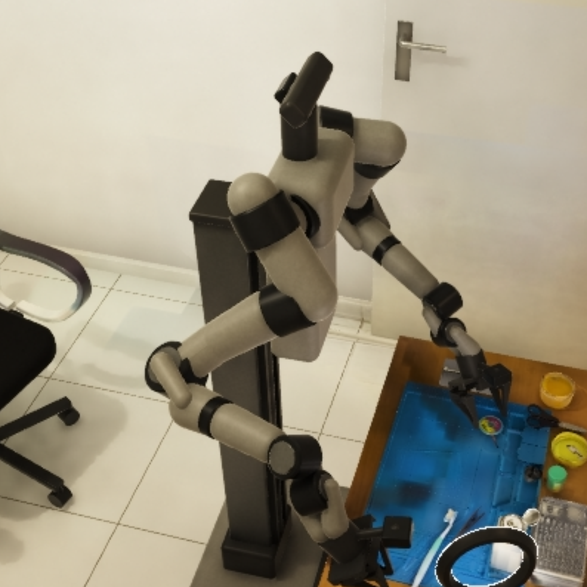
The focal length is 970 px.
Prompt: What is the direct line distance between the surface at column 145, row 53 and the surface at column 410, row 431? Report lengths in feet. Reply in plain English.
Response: Straight line: 4.9ft.

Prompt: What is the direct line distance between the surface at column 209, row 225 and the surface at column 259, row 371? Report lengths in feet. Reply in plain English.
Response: Straight line: 1.2ft.

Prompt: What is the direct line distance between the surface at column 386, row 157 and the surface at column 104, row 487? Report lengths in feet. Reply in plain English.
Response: Straight line: 4.9ft.

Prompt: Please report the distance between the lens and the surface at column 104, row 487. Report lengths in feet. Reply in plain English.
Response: Around 9.1ft.

